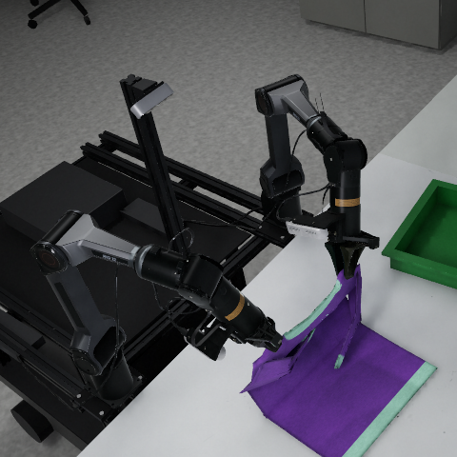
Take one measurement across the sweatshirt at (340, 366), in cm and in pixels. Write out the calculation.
True size ≈ 25.6 cm
Edge pixels: (296, 325), (395, 417)
Apparent size = sqrt((395 - 296)^2 + (417 - 325)^2) = 135 px
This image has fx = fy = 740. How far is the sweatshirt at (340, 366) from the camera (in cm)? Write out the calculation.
Depth = focal length * true size / apparent size = 740 * 25.6 / 135 = 140.3 cm
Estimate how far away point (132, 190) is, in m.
2.082
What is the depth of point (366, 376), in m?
1.462
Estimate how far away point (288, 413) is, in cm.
141.6
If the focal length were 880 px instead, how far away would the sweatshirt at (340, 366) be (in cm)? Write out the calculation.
Depth = focal length * true size / apparent size = 880 * 25.6 / 135 = 166.9 cm
